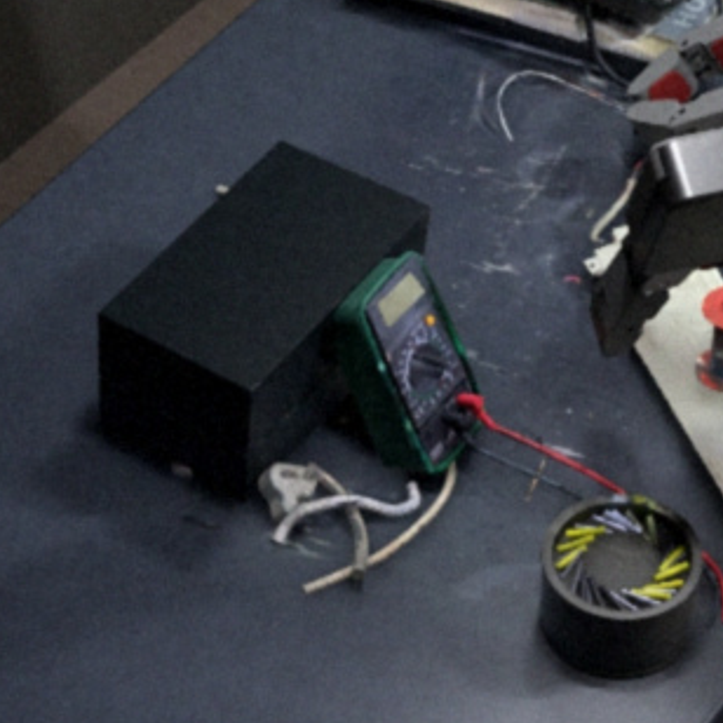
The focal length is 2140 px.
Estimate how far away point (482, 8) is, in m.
1.85
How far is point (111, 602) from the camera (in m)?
1.52
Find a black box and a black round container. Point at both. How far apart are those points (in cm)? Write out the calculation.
Black box: at (226, 308), depth: about 151.7 cm
Black round container: at (634, 604), depth: about 140.6 cm
Difference in the image plane: about 33.5 cm
Depth difference = 151.7 - 140.6 = 11.1 cm
Straight-line distance = sqrt(difference in the image plane^2 + depth difference^2) = sqrt(33.5^2 + 11.1^2) = 35.3 cm
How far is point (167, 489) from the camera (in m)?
1.58
